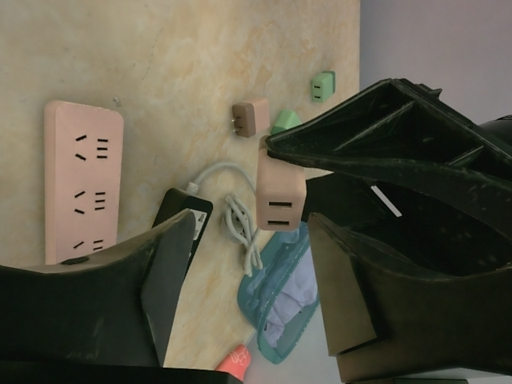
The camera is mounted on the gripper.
Need to know: does aligning with the pink power strip seen at (x=97, y=149) require a leftward move of the jaws?
Options: Yes | No
Yes
Need to know: does aligning with the bundled grey cable seen at (x=231, y=231) require a leftward move of the jaws?
Options: Yes | No
Yes
Need to know: does aligning with pixel (x=301, y=17) require a leftward move of the jaws?
Options: No | Yes
No
Need to know: does aligning with pixel (x=173, y=116) require a leftward move of the jaws?
Options: No | Yes
Yes
Need to know: does aligning with pixel (x=8, y=80) require a leftward move of the jaws?
Options: Yes | No
Yes
How much approach distance remains between the fingertips and pixel (x=301, y=17)?
Options: 63.9 inches | 14.0 inches | 29.9 inches
14.0 inches
